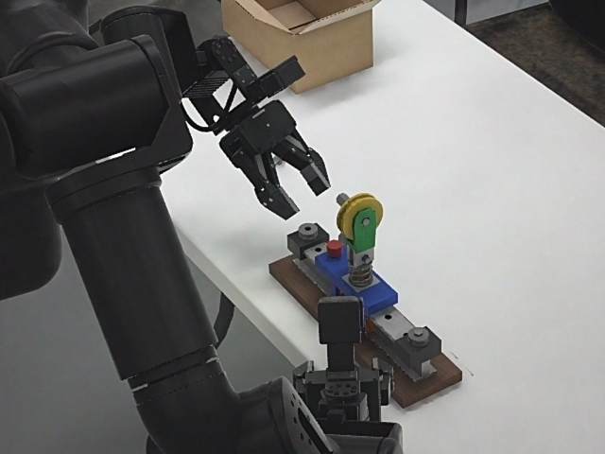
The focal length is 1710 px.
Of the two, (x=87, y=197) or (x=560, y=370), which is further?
(x=560, y=370)

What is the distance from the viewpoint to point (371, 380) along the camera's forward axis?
1.81 metres

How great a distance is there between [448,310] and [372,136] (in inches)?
15.02

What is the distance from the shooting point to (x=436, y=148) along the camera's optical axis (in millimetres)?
2354

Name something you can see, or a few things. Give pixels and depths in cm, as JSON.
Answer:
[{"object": "stop", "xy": [301, 239], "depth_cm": 210.2}, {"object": "green bracket", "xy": [365, 237], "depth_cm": 197.1}, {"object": "spring", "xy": [368, 281], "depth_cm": 201.6}, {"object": "sheave", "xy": [345, 216], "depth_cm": 194.2}]

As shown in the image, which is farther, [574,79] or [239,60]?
[574,79]

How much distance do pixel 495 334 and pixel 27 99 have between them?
87.4 cm

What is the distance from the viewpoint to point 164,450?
4.483 ft

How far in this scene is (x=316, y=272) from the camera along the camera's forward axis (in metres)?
2.12

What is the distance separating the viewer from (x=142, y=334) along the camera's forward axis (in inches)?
52.62

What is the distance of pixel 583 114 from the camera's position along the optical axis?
2.40 m

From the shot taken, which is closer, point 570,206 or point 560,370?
point 560,370

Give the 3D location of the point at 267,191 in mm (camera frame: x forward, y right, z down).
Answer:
(2087, -43, -43)

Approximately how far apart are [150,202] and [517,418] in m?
0.72

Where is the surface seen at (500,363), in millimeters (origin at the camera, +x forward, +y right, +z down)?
(2008, 233, 161)

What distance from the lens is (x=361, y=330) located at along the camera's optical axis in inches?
79.58

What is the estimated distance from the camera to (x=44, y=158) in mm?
1344

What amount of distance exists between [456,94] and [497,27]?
0.91m
